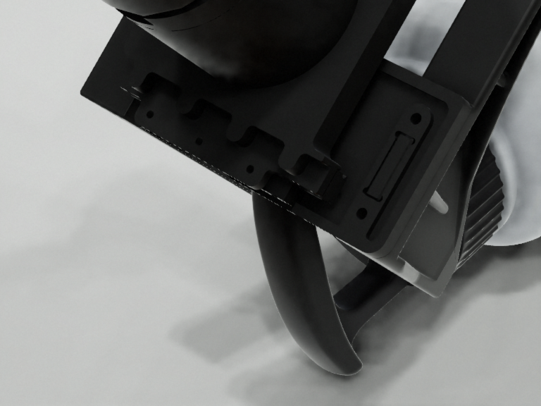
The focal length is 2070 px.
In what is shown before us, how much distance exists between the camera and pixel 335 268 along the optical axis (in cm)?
70.0

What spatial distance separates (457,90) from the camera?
572mm

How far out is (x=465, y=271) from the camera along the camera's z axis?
69.5 cm

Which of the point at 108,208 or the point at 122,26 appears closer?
the point at 122,26

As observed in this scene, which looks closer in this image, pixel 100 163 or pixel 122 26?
pixel 122 26

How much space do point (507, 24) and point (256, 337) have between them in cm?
15.9

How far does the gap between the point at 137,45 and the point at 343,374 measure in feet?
0.427

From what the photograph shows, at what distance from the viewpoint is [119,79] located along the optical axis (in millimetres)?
607

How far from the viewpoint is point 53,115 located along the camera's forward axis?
30.53 inches

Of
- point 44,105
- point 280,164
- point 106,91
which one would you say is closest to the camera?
point 280,164

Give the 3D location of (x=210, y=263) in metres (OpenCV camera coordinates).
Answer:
(-0.020, 0.021, 0.707)

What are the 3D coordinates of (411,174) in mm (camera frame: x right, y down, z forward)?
(38, -8, 566)

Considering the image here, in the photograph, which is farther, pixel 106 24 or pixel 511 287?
pixel 106 24

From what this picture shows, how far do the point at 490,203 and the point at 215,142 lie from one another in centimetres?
10.5

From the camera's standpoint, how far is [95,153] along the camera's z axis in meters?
0.757

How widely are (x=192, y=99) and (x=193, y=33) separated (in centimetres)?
4.9

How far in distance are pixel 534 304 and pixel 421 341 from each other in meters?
0.041

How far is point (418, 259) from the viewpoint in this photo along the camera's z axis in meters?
0.618

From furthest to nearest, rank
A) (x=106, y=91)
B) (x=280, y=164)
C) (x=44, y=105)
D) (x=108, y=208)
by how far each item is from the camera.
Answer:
(x=44, y=105)
(x=108, y=208)
(x=106, y=91)
(x=280, y=164)

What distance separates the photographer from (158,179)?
743 mm

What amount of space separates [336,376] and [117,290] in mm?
86

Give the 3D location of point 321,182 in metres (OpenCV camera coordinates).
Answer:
(0.014, -0.006, 0.563)

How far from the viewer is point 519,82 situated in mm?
640
